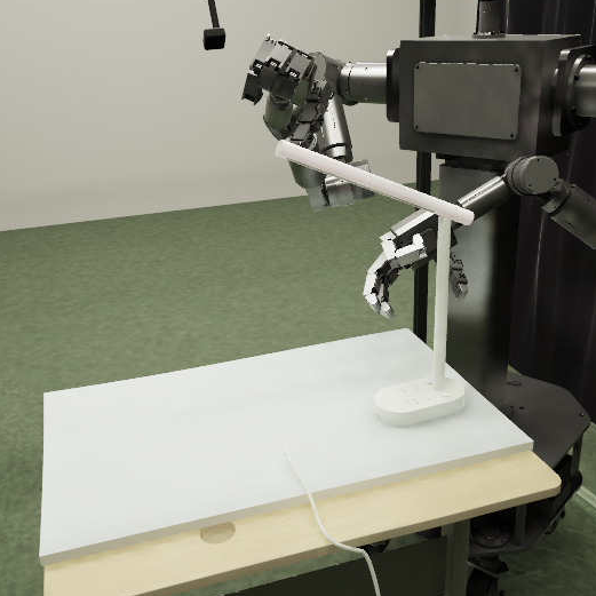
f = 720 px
Looking through the camera, the white desk lamp at pixel <440, 390> is about 4.3 ft away.
For the spot at <524, 547> versus the spot at <384, 532>, closer to the camera is the spot at <384, 532>.
Along the camera's viewing axis, the spot at <551, 111> is 4.6 ft out.
Depth-wise, of the spot at <487, 380> and the spot at <541, 184>, the nearer is the spot at <541, 184>.
Measured from the camera, the spot at <384, 66> is 5.3 ft away.
The real-world distance between the spot at <413, 556> and the white desk lamp at pixel <440, 390> is approximately 1.2 ft.
The spot at <413, 556> sits 4.6 ft from the camera.
